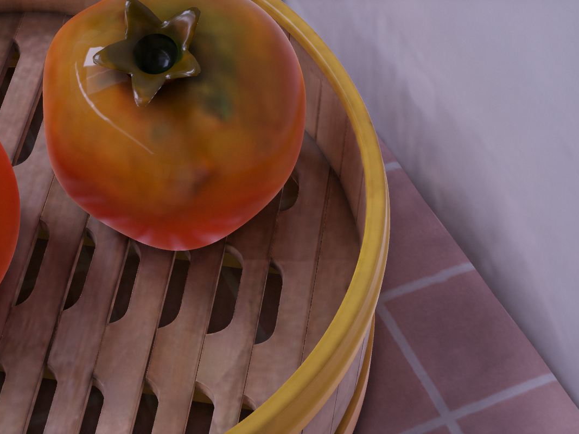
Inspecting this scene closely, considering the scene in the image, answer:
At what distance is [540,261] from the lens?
0.446m

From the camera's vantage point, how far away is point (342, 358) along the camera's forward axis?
0.382 metres

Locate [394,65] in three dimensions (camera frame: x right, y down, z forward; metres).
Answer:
(0.035, -0.050, 0.491)

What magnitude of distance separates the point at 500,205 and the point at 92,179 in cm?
13.1

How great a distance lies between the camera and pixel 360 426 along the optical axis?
0.440 meters

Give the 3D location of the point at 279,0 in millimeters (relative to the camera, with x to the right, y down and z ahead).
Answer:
(-3, -67, 457)

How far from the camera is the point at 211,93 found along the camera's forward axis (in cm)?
39.3

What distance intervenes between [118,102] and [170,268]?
0.067m

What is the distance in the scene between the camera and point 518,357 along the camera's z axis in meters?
0.457

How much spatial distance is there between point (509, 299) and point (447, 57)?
0.080 m

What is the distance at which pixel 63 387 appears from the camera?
0.411 m

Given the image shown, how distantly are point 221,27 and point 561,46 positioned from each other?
0.092 meters

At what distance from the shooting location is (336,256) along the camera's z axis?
444mm

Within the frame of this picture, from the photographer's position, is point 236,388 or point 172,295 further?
point 172,295

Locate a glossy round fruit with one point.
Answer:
(220, 113)

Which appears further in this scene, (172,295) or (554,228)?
(172,295)

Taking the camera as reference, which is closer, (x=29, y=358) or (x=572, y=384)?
(x=29, y=358)

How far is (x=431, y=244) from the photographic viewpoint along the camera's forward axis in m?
0.483
